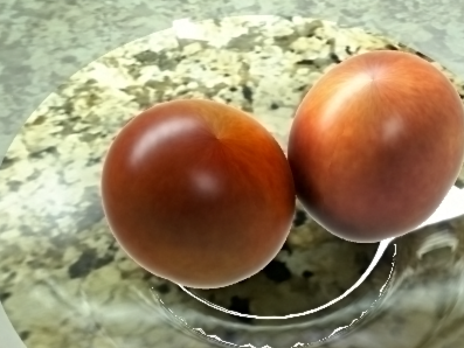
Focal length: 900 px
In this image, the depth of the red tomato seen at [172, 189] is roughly 28.7 centimetres.
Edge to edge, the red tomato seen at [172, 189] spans 6.6 centimetres.
